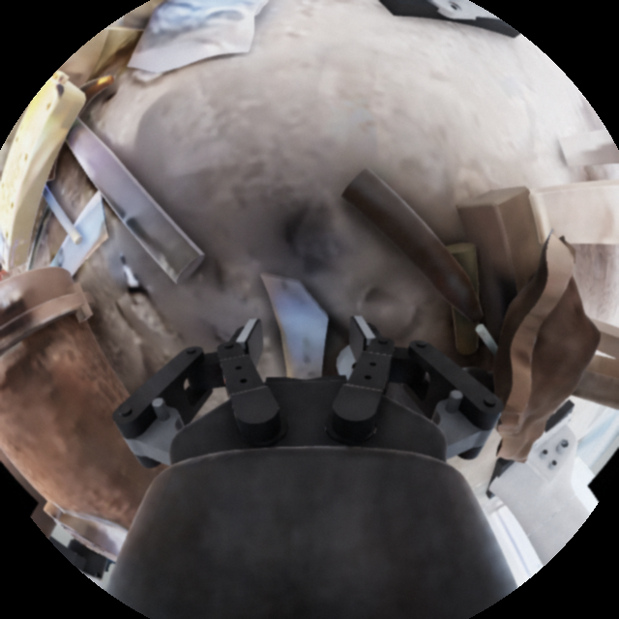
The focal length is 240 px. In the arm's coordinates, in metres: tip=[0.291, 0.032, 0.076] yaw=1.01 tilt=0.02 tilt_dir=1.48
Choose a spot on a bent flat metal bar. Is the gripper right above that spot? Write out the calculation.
Bent flat metal bar: at (305, 316)
Going straight down, the gripper lands at: (305, 328)
Offset right in the picture ≈ 0.000 m
Offset up in the picture ≈ 0.009 m
Picture right, in the arm's axes = (cos(yaw), sin(yaw)) = (cos(1.01), sin(1.01)) = (0.532, 0.847)
Picture up, in the arm's axes = (-sin(yaw), cos(yaw)) = (-0.847, 0.532)
Move = offset right × picture right + offset up × picture up = 0.000 × (0.532, 0.847) + 0.009 × (-0.847, 0.532) = (-0.008, 0.005) m
Target = tip + move = (0.291, 0.032) + (-0.008, 0.005) = (0.283, 0.037) m
Distance to move = √((-0.008)² + 0.005²) = 0.009 m
Lined up (within 0.02 m)? 0.009 < 0.02, so yes
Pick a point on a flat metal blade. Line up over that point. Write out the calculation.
Flat metal blade: at (87, 221)
Going straight down, the gripper lands at: (305, 328)
Offset right in the picture ≈ -0.182 m
Offset up in the picture ≈ 0.097 m
Picture right, in the arm's axes = (cos(yaw), sin(yaw)) = (cos(1.01), sin(1.01)) = (0.532, 0.847)
Picture up, in the arm's axes = (-sin(yaw), cos(yaw)) = (-0.847, 0.532)
Move = offset right × picture right + offset up × picture up = -0.182 × (0.532, 0.847) + 0.097 × (-0.847, 0.532) = (-0.179, -0.103) m
Target = tip + move = (0.291, 0.032) + (-0.179, -0.103) = (0.112, -0.071) m
Distance to move = √((-0.179)² + (-0.103)²) = 0.207 m
Lined up before moving (within 0.02 m)? 0.207 ≥ 0.02, so no
